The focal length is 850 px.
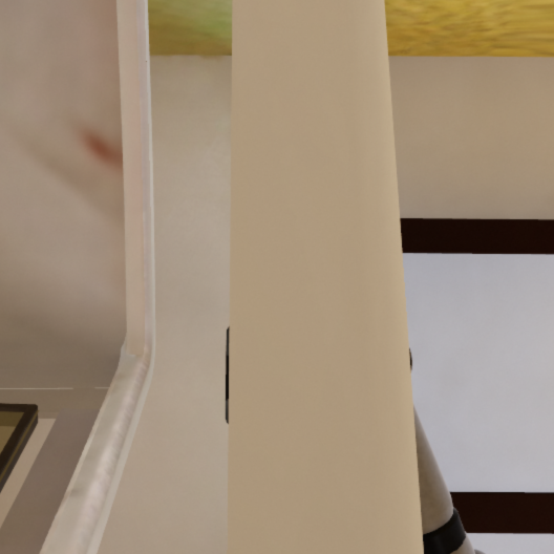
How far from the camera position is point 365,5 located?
110 mm

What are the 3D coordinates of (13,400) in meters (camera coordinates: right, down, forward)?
(-0.114, 0.052, 0.380)

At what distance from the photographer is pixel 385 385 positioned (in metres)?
0.097

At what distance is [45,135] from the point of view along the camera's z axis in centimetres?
36.6

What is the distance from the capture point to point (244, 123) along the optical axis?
0.102m

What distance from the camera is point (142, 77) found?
360 millimetres

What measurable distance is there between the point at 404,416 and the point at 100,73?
29.4 cm

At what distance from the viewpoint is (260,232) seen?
99 millimetres

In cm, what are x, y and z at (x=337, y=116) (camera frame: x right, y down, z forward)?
(0.8, -2.0, 10.4)

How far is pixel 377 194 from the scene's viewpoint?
0.339ft

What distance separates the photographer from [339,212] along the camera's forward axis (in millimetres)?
101

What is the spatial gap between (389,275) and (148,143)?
0.937ft

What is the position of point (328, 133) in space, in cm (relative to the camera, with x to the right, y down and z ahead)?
(0.6, -1.8, 10.4)

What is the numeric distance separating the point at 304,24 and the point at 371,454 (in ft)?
0.174

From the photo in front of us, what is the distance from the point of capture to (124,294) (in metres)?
0.393
